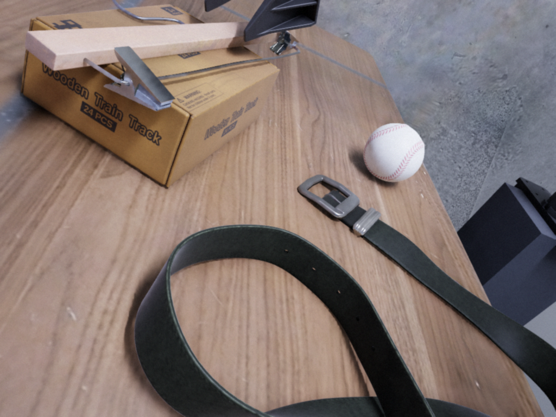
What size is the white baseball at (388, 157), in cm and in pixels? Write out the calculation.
Real span ≈ 6.9 cm
Edges: (372, 174), (415, 131)
Apparent span = √((415 - 372)² + (174 - 131)²) = 61 px
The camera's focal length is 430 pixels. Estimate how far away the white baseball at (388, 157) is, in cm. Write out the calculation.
Depth = focal length × real span / apparent span = 430 × 6.9 / 61 = 48.6 cm
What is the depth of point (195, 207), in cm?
34.7
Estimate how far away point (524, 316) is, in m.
0.78
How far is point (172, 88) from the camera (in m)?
0.33
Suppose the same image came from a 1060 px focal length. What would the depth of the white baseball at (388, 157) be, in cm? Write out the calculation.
Depth = focal length × real span / apparent span = 1060 × 6.9 / 61 = 119.9 cm
